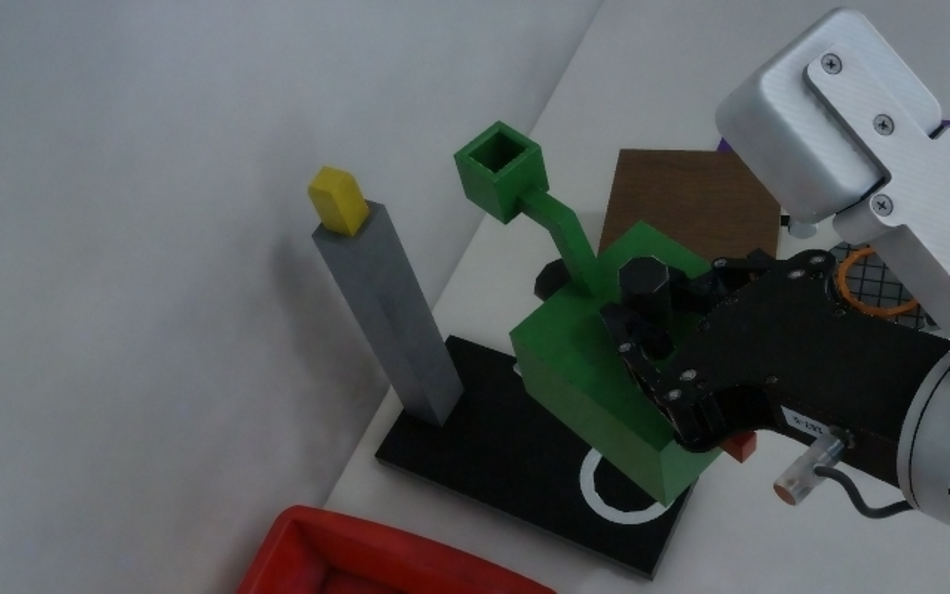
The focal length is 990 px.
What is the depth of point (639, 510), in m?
0.599
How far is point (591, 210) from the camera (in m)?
0.761
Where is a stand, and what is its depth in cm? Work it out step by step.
Pixel: (443, 426)
Edges: (401, 473), (505, 353)
Apparent span = √((505 - 401)² + (473 - 353)²) = 159 px
Actual span ≈ 10.9 cm
Depth = focal length × actual span / apparent span = 990 × 10.9 / 159 = 67.9 cm
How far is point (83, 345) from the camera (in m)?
0.439
